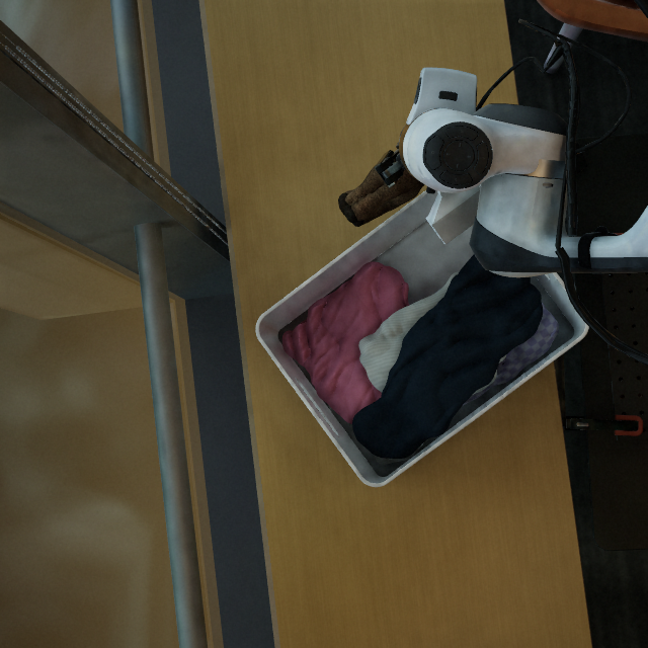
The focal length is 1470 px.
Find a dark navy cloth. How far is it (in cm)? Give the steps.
Position in the image: (468, 342)
Edge pixels: (410, 329), (478, 389)
Size in the image = sqrt((478 - 410)**2 + (389 - 329)**2) = 91 px
Real size ~ 12.8 cm
Depth = focal length * real size / size in the image = 1470 * 12.8 / 91 = 206.8 cm
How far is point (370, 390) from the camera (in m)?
2.12
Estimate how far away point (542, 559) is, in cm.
213.4
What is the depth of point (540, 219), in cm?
156.5
